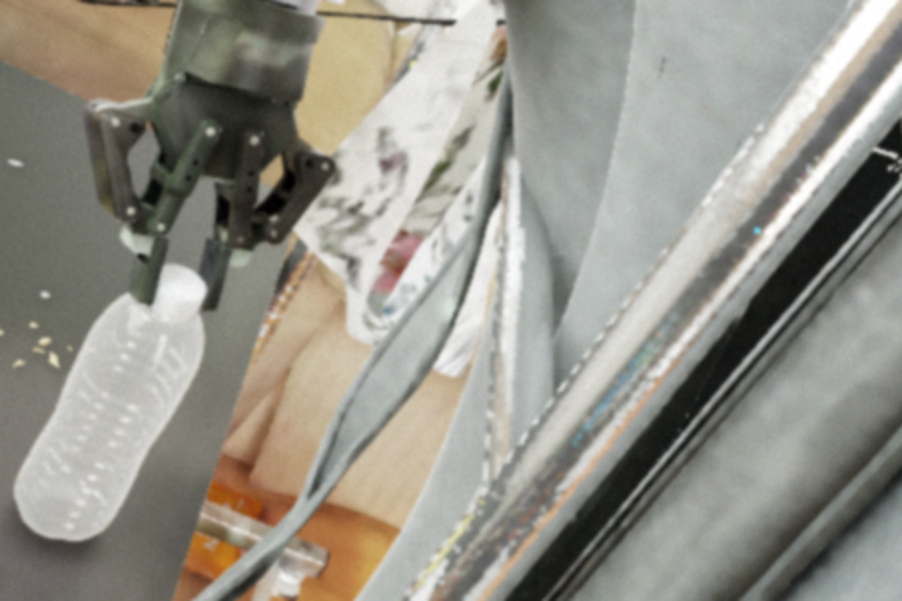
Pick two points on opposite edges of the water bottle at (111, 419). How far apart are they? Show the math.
True size: about 5.6 cm
Edges: (62, 395), (153, 441)
Size in pixels = sqrt((153 - 62)^2 + (441 - 395)^2) = 102 px
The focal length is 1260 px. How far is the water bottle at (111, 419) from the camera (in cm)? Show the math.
Depth = focal length * true size / size in pixels = 1260 * 5.6 / 102 = 69.2 cm
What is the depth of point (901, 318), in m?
0.316
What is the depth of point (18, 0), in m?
1.194
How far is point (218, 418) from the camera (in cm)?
92.1
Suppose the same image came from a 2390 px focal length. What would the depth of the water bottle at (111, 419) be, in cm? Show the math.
Depth = focal length * true size / size in pixels = 2390 * 5.6 / 102 = 131.2 cm
